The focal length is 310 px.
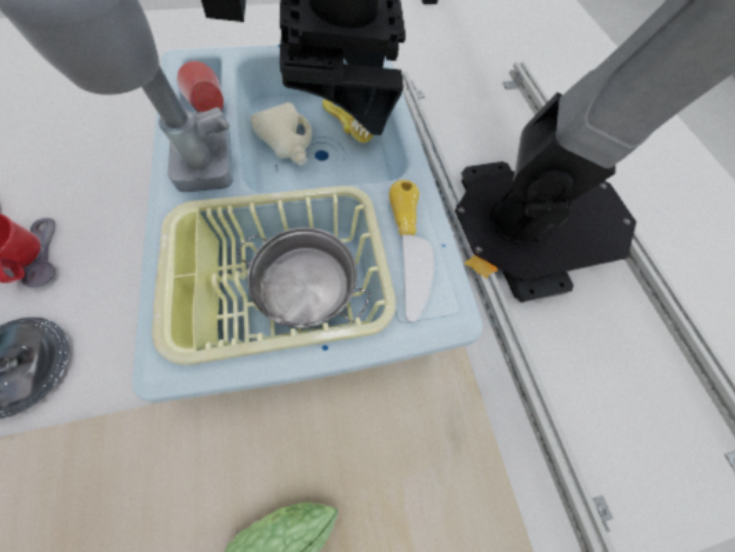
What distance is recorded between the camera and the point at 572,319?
1.231 feet

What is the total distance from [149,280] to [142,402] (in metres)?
0.137

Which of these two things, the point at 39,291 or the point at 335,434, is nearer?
the point at 335,434

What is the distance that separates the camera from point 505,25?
611 mm

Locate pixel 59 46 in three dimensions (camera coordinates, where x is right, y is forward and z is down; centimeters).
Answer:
(-8.1, 7.8, -6.1)

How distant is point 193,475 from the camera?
0.866 feet

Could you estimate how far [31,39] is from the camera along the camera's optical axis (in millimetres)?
77

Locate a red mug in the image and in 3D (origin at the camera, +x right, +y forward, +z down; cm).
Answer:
(19, 247), at (-36.8, 30.9, -3.0)

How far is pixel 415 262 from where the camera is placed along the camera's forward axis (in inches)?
10.31

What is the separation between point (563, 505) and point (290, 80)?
449 mm

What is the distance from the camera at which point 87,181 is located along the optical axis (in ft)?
1.251

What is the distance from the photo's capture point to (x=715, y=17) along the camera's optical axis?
17.8cm

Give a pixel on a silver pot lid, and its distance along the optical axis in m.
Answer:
(17,365), 0.283 m

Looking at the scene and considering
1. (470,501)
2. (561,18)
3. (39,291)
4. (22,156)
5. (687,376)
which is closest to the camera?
(470,501)

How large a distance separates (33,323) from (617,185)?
0.751m

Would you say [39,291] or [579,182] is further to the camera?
[39,291]

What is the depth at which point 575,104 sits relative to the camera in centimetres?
25.3

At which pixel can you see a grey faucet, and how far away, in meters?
(111, 47), 0.083 meters

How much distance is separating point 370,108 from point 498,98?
1.109ft

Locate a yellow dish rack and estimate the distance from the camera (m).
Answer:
(189, 312), 0.256 m

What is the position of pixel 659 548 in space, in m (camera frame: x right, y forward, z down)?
(0.266, 0.293, 0.249)
